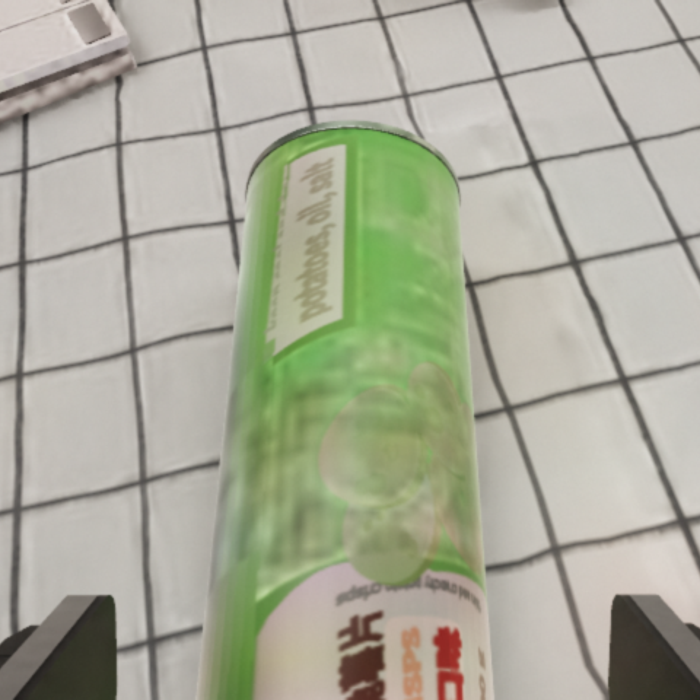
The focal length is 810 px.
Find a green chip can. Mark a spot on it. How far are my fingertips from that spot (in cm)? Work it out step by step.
Where the fingertips would meet: pixel (366, 632), depth ~ 14.6 cm
Green chip can: pixel (366, 411), depth ~ 18.2 cm
Ahead = object depth - fingertip depth = 18.2 - 14.6 = 3.6 cm
Right of the fingertips ~ -0.1 cm
Down from the fingertips ~ -3.7 cm
Distance = sqrt(ahead**2 + right**2 + down**2) = sqrt(3.6**2 + (-0.1)**2 + (-3.7)**2) = 5.2 cm
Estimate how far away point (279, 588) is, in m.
0.164
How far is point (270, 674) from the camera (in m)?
0.156
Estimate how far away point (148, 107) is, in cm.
32.8
